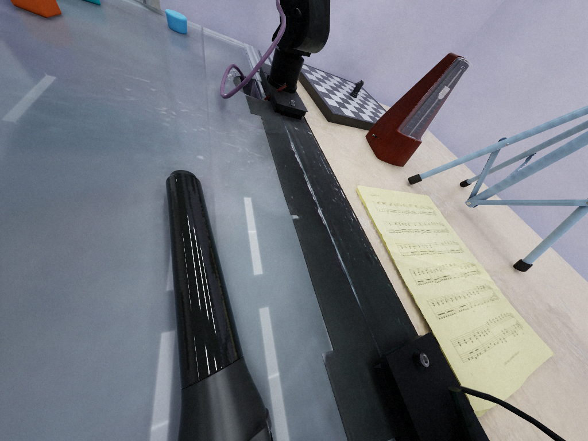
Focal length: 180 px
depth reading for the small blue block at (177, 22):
40 cm.
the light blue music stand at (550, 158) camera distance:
32 cm.
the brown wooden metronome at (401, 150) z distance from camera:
42 cm.
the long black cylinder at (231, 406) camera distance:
9 cm.
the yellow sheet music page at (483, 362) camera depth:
20 cm.
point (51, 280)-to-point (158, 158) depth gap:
9 cm.
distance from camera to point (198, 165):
22 cm.
